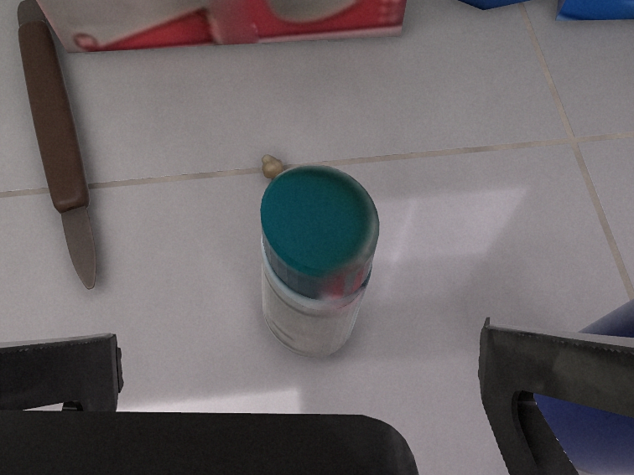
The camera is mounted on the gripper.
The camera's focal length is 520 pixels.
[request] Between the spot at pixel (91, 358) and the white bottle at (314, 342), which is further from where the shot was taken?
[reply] white bottle at (314, 342)
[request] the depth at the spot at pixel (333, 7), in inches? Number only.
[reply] 11.0
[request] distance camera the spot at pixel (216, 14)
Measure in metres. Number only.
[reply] 0.278
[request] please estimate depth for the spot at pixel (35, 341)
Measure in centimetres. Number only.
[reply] 8.5
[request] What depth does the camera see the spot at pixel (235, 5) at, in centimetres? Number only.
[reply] 27.3
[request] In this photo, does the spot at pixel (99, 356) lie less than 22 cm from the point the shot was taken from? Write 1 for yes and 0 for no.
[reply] 1
